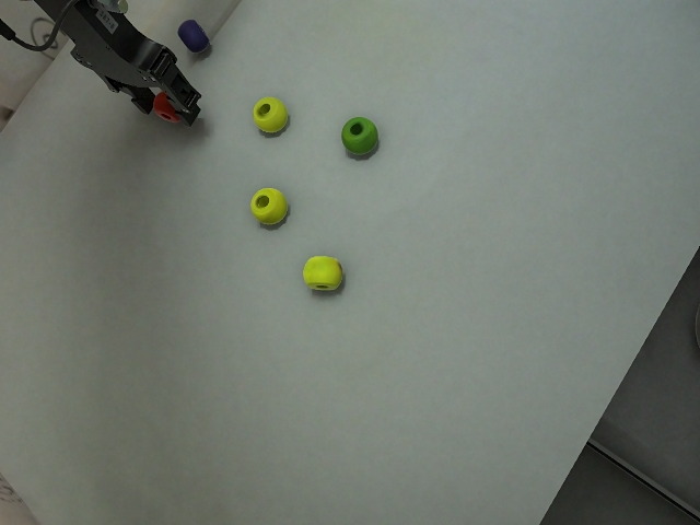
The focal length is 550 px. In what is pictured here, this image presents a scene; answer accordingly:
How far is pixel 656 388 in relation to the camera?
28.92 inches

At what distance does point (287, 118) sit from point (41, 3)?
186mm

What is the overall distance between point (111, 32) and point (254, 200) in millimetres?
152

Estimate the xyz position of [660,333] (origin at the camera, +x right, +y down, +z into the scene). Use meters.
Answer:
(0.426, 0.097, 0.752)

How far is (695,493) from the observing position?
695 millimetres

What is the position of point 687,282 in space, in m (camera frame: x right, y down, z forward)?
(0.468, 0.028, 0.759)

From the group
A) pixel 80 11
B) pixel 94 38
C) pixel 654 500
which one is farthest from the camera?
pixel 654 500

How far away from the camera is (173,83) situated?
0.426 m

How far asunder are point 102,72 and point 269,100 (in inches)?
5.29

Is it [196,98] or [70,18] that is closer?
[70,18]

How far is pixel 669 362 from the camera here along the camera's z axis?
0.739 meters

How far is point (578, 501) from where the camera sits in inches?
37.82

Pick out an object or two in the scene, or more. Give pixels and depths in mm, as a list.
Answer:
- yellow bead [269,116]: 441 mm

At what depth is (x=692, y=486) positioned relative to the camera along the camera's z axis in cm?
69.5

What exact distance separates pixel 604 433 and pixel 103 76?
733 mm

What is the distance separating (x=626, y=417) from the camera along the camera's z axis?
73.6cm

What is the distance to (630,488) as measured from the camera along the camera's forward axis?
3.093ft

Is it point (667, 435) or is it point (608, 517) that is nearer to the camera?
point (667, 435)
